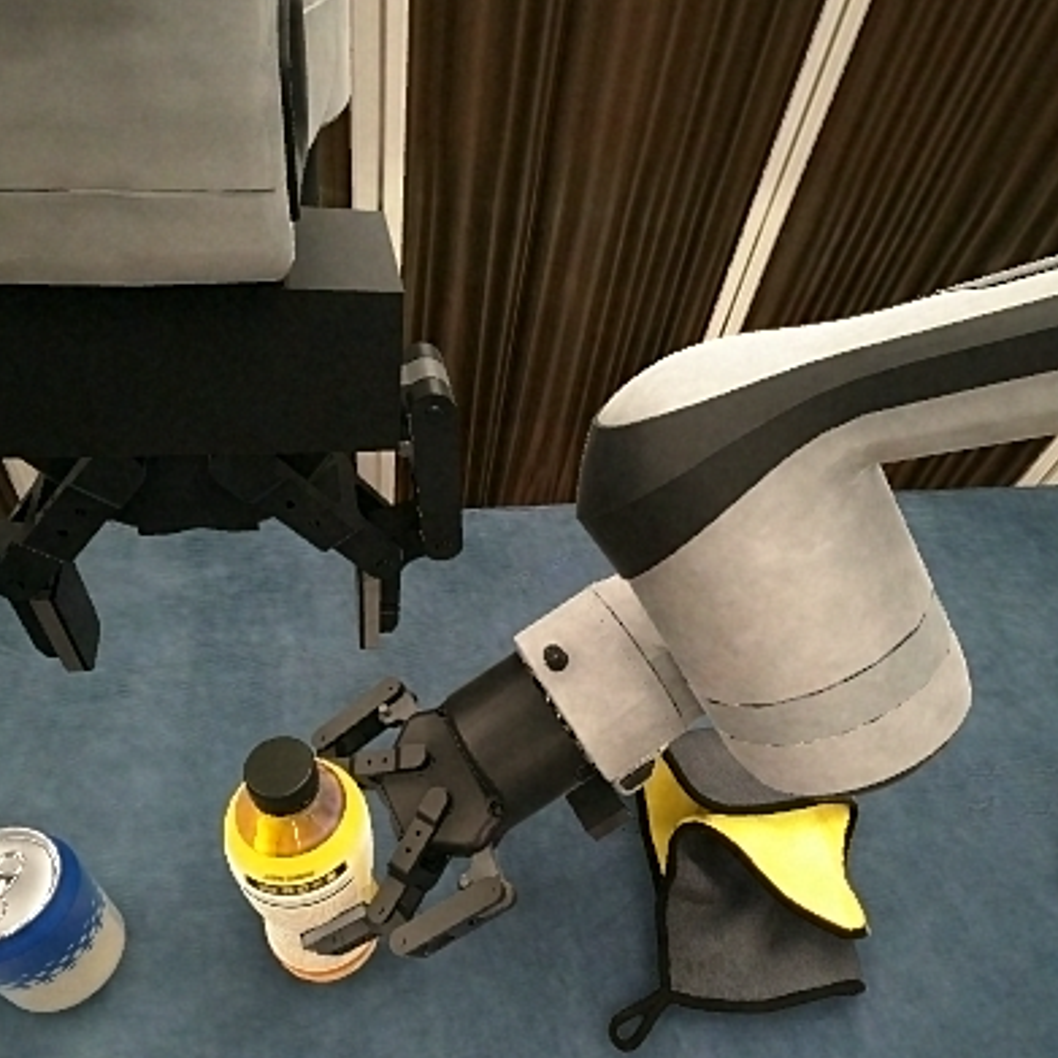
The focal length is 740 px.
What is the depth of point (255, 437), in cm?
10.7
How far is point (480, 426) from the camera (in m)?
1.07
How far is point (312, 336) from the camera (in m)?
0.10
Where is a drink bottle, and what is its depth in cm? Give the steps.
Location: (277, 867)
Edge pixels: (246, 897), (373, 852)
Apparent size = sqrt((373 - 246)**2 + (897 - 852)**2) = 135 px
True size ~ 6.0 cm
Distance from the camera = focal length * true size / apparent size = 740 * 6.0 / 135 = 32.9 cm
